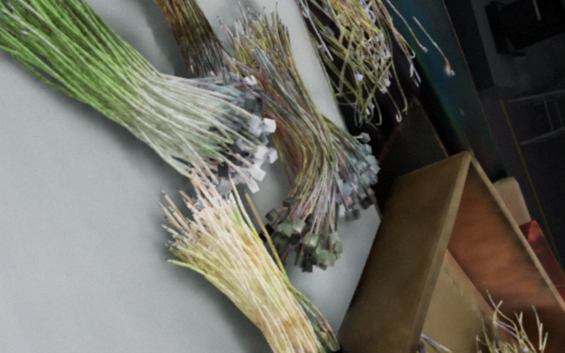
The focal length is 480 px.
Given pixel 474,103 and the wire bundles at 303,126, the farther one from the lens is pixel 474,103.
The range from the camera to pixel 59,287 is 171 millimetres.
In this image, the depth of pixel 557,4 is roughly 521 millimetres.
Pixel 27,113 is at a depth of 177 millimetres.
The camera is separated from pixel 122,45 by 188 millimetres.
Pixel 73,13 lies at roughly 178 millimetres from the camera.
